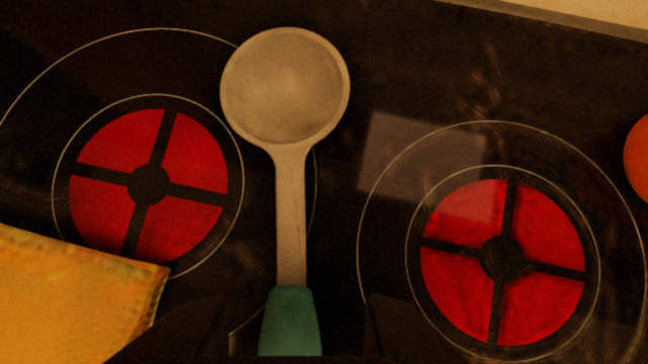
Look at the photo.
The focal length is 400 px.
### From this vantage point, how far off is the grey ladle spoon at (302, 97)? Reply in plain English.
About 13.0 centimeters from the camera.

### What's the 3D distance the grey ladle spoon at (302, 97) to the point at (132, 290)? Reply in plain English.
7.6 centimeters or so.

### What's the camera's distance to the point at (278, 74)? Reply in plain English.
About 12.9 centimeters from the camera.

